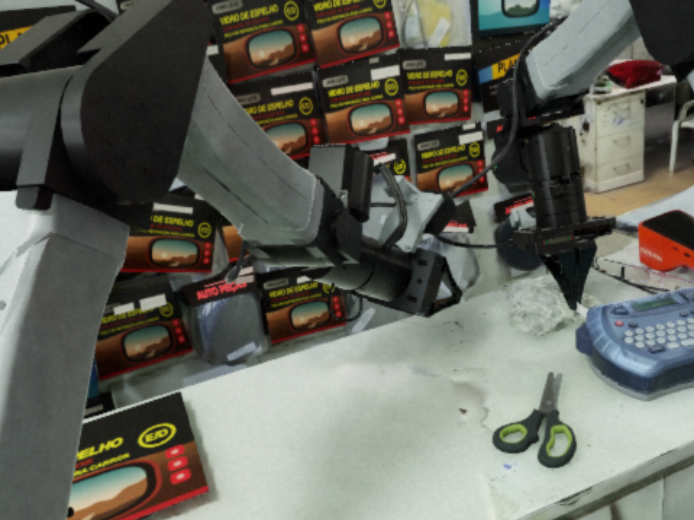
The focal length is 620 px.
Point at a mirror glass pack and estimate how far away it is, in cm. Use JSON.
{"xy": [216, 322], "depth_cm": 162.0}
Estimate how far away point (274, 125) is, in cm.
151.5
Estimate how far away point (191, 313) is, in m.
1.593
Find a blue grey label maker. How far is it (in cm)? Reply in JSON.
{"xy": [667, 329], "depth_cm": 61.7}
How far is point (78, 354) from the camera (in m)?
0.274
